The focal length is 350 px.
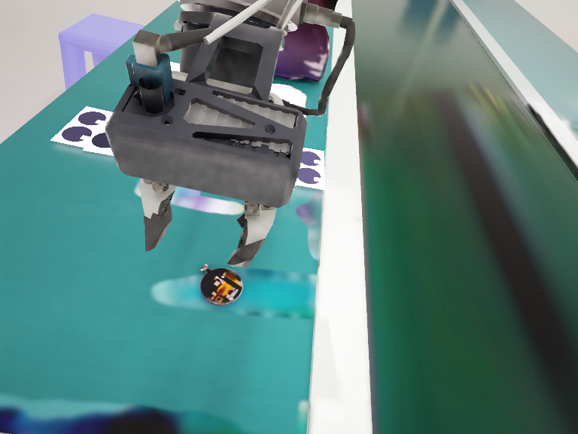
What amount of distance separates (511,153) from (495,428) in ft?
1.85

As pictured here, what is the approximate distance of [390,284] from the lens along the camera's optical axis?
428mm

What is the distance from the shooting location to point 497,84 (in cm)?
96.5

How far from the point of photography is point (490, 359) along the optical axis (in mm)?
383

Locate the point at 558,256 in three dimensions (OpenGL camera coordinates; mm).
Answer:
(400, -59, -520)

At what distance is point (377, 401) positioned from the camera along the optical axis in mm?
331

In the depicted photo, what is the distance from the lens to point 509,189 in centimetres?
62.0

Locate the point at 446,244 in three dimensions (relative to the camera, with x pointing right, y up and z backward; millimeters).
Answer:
(223, -39, -495)

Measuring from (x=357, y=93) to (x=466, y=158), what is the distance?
269mm

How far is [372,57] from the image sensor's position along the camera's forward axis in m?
0.93

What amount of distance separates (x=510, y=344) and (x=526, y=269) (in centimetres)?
13.9

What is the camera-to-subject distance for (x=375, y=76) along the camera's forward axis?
0.85 metres

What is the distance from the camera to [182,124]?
119mm

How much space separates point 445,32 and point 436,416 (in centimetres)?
127.9

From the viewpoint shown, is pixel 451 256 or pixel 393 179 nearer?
pixel 451 256

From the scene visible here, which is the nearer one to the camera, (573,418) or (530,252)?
(573,418)

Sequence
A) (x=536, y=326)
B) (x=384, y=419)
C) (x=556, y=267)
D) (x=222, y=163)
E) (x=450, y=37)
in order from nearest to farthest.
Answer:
1. (x=222, y=163)
2. (x=384, y=419)
3. (x=536, y=326)
4. (x=556, y=267)
5. (x=450, y=37)
